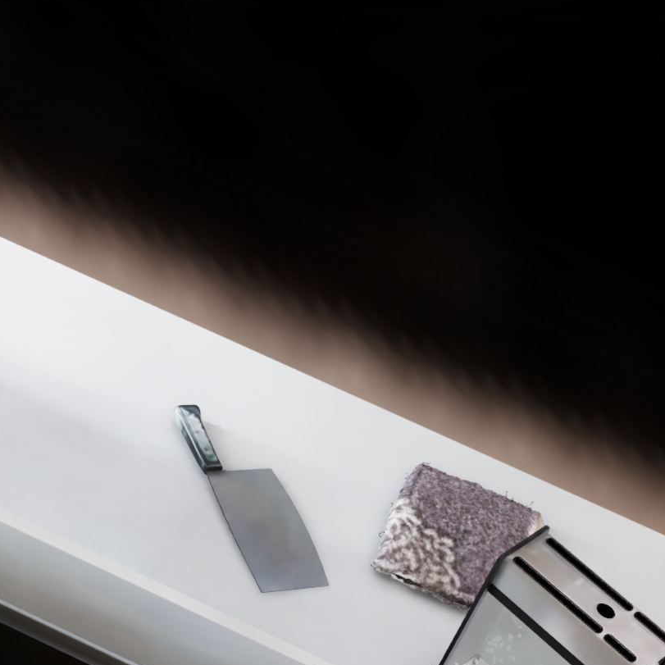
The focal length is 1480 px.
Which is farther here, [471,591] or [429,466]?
[429,466]

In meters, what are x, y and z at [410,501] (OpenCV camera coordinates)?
(0.090, 0.195, 1.711)

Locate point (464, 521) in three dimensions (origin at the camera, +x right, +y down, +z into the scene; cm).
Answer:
(15.2, 21.8, 170.9)

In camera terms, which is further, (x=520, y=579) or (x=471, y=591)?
(x=471, y=591)

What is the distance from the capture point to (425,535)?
167.1 cm

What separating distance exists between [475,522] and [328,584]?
0.705 feet

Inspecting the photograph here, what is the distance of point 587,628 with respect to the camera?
4.440ft

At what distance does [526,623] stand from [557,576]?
2.12 inches

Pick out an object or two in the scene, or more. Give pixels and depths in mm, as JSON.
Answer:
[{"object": "cleaver", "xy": [268, 524], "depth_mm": 1632}]

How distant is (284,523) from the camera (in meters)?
1.642

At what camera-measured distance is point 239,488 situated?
166.1 centimetres

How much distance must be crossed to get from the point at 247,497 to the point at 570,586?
41.6 cm

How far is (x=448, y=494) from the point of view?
1.741 meters

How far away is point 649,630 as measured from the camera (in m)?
1.377

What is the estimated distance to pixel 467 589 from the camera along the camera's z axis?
1626 millimetres

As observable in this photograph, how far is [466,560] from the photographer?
1.661 m

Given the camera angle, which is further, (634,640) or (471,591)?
(471,591)

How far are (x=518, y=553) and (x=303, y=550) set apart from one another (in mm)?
299
